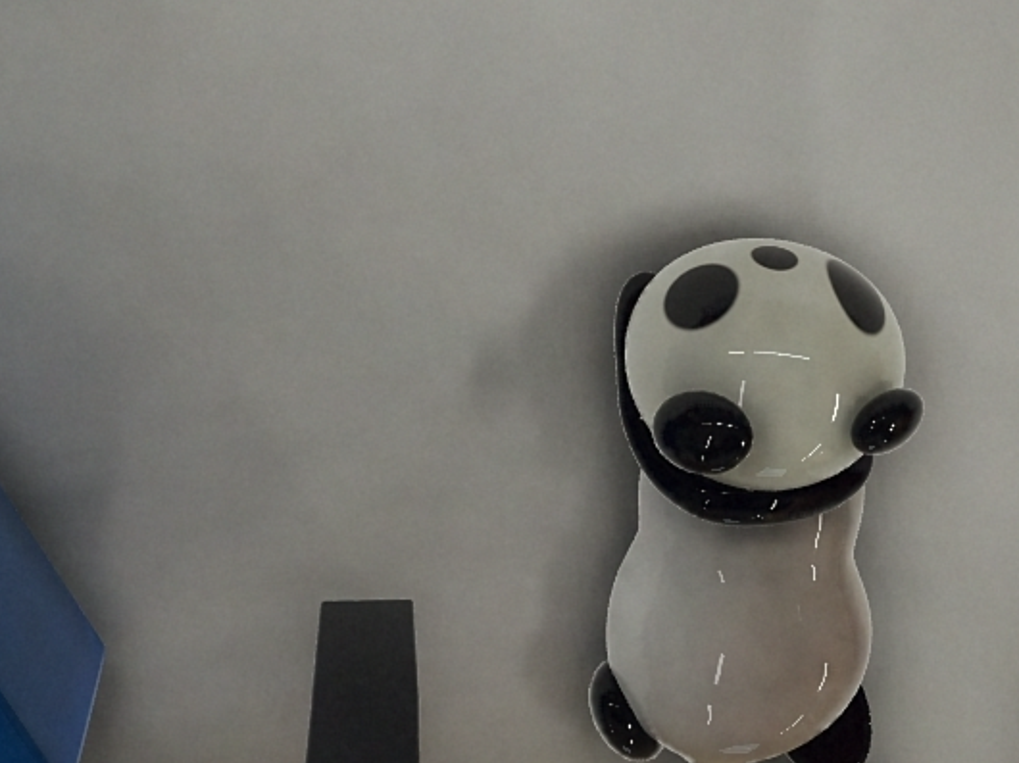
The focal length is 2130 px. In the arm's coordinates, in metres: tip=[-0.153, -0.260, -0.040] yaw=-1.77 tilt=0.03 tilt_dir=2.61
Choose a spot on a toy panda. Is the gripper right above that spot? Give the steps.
Toy panda: at (762, 396)
Where the gripper would land: (682, 585)
Offset right in the image ≈ 0.004 m
Offset up in the image ≈ 0.022 m
Image right, in the arm's axes = (cos(yaw), sin(yaw)) = (cos(-1.77), sin(-1.77)) = (-0.198, -0.980)
Image up, in the arm's axes = (-sin(yaw), cos(yaw)) = (0.980, -0.198)
Move = offset right × image right + offset up × image up = 0.004 × (-0.198, -0.980) + 0.022 × (0.980, -0.198) = (0.021, -0.008) m
Target = tip + move = (-0.153, -0.260) + (0.021, -0.008) = (-0.132, -0.268) m
Distance to move = √(0.021² + (-0.008)²) = 0.022 m
Lined up (within 0.02 m)? 0.022 ≥ 0.02, so no
